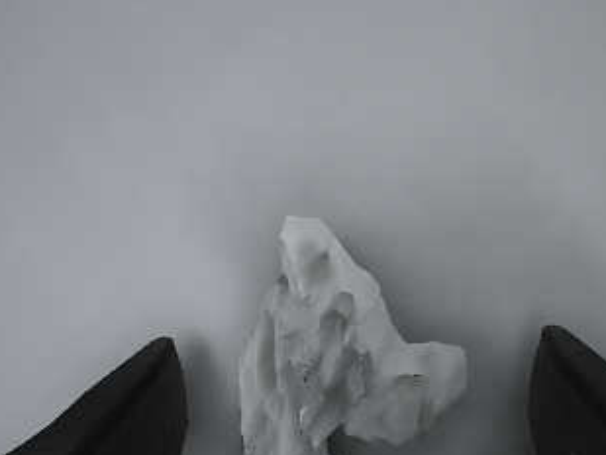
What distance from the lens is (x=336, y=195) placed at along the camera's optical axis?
0.456 feet

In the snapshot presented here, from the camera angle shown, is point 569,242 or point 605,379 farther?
point 569,242

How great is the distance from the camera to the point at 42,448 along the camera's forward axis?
0.283ft

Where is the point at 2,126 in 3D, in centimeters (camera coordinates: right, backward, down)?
(-7.2, -14.8, -2.5)

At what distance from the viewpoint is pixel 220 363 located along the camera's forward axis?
13.3cm

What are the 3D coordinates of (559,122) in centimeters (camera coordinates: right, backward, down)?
(6.6, -13.9, -2.7)

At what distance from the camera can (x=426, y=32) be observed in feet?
0.48

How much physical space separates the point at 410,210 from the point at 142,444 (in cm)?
7.5

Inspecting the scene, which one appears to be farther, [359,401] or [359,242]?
[359,242]

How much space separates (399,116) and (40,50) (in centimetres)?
9.3

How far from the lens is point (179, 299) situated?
13.6 cm

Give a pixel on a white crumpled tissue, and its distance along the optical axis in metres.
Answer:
(318,322), 0.107 metres

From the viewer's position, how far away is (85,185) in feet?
0.47

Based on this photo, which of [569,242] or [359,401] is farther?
[569,242]

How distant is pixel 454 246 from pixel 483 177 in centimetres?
1.9

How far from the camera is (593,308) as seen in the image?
0.13 m

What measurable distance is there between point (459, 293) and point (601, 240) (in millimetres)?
38

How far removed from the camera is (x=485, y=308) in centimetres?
13.1
